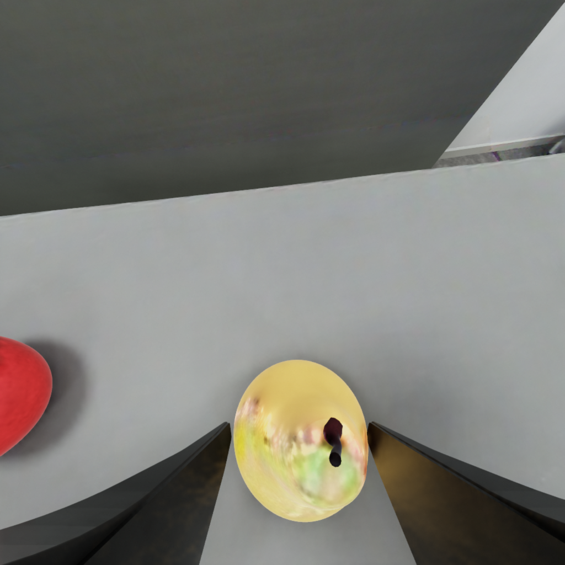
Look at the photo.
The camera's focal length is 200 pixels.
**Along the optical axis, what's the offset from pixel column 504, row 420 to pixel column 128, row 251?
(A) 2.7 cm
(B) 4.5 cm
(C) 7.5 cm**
(B)

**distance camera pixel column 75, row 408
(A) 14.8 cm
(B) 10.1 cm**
(A)

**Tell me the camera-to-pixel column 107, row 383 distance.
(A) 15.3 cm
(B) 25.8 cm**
(A)

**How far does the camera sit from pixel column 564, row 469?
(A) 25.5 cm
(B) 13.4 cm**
(B)

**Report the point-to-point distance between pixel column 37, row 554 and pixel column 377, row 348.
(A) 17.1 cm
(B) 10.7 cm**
(A)

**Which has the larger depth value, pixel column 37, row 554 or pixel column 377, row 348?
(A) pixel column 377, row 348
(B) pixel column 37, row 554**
(A)

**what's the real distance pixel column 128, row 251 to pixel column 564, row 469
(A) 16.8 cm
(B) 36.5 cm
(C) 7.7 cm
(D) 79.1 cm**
(B)

